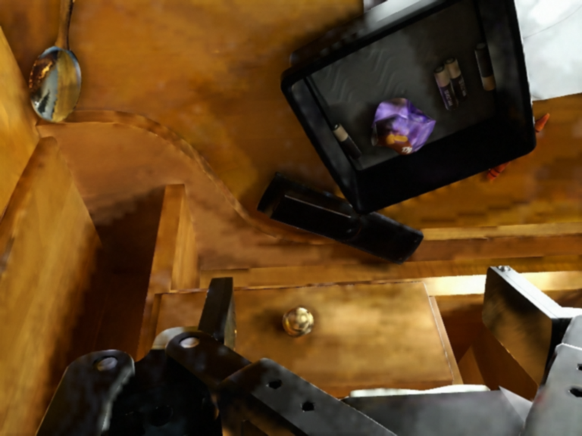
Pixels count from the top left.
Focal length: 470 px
Checking: how far is the metal spoon seen at 54,88 from my camera right now (centimeters)? Roughly is fine. Leave out the unit.
=> 39
Give me the range from the camera to the thin battery seen at 356,155. I need it in centimeters. Roughly is fine. Leave out the unit.
=> 45
I'd like to know which is nearer the camera: pixel 349,160 or pixel 205,69.
=> pixel 205,69
What is the depth value of pixel 389,107 (centimeters)? Roughly is fine. Leave out the unit.
=> 41
